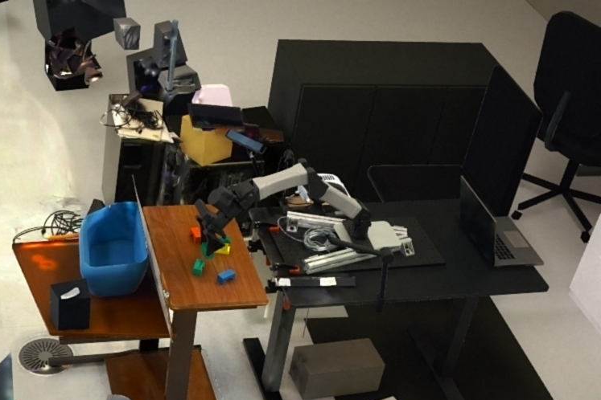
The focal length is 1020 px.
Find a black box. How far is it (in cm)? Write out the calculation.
Pixel: (73, 308)
Opposite edges: (70, 281), (70, 330)
Size in the image = 330 - 281 = 49 px
Physical size: about 16.8 cm
Distance from the camera = focal length * physical size / size in the image = 1020 * 16.8 / 49 = 349.7 cm
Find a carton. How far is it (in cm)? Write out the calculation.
Pixel: (319, 365)
Opposite edges: (289, 374), (384, 363)
Size in the image = sqrt((384 - 289)^2 + (374 - 363)^2) = 96 px
Physical size: about 39.5 cm
Distance from the camera = focal length * physical size / size in the image = 1020 * 39.5 / 96 = 419.7 cm
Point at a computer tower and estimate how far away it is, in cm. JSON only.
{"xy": [150, 148], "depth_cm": 468.6}
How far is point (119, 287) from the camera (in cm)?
358.8
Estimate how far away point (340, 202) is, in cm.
359.3
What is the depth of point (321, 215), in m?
3.955
